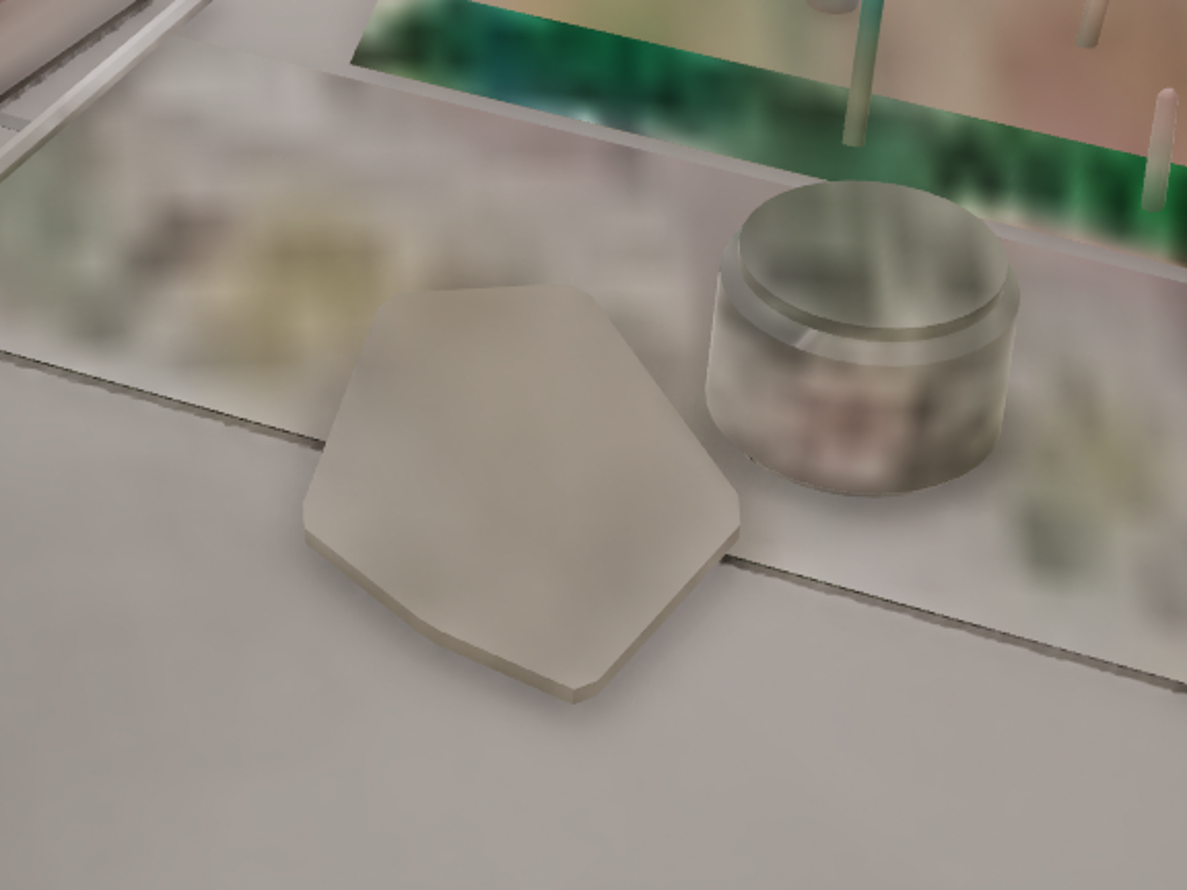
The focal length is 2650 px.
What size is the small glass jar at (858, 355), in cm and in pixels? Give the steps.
Physical size ≈ 6.2 cm
Edges: (839, 494), (883, 183)
Size in the image = √((883 − 839)² + (494 − 183)²) = 314 px
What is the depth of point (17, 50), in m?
0.62
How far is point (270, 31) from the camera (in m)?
0.63
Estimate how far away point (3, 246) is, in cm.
55.2
